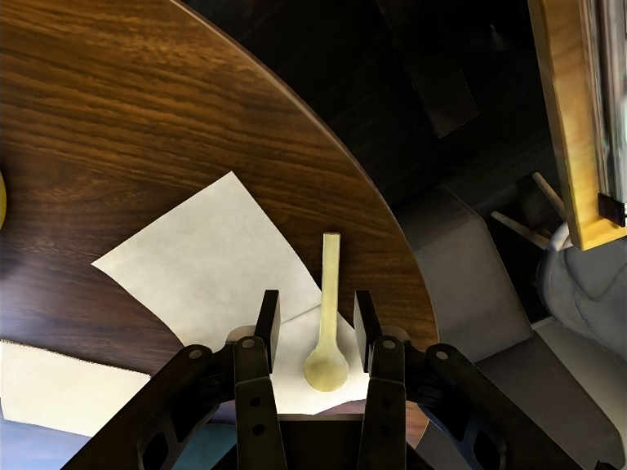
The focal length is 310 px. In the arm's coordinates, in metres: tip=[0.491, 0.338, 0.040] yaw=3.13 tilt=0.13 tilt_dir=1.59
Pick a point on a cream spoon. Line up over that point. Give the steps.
Cream spoon: at (331, 372)
Where the gripper would land: (316, 252)
Offset right in the picture ≈ 0.012 m
Offset up in the picture ≈ -0.116 m
Picture right, in the arm's axes = (cos(yaw), sin(yaw)) = (cos(3.13), sin(3.13)) = (-1.000, 0.012)
Picture up, in the arm's axes = (-sin(yaw), cos(yaw)) = (-0.012, -1.000)
Move = offset right · picture right + offset up · picture up = 0.012 · (-1.000, 0.012) + (-0.116) · (-0.012, -1.000) = (-0.011, 0.116) m
Goal = tip + move = (0.491, 0.338) + (-0.011, 0.116) = (0.480, 0.454) m
Length of the move = √((-0.011)² + 0.116²) = 0.117 m
Lined up to begin with (within 0.02 m)? 0.117 ≥ 0.02, so no
